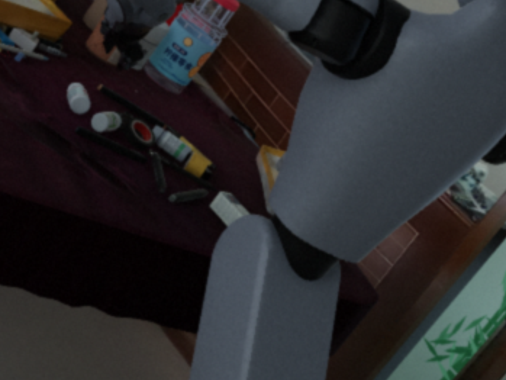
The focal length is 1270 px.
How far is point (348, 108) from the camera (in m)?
1.800
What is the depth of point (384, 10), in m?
1.751
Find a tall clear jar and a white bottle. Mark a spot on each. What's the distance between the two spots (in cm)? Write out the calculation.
Tall clear jar: pixel (205, 36), depth ≈ 265.0 cm
White bottle: pixel (176, 147), depth ≈ 234.5 cm
Offset in the image plane ≈ 25.1 cm
Depth offset = 265.0 - 234.5 = 30.5 cm
Distance = √(offset in the image plane² + depth offset²) = √(25.1² + 30.5²) = 39.5 cm
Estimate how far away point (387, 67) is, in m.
1.766
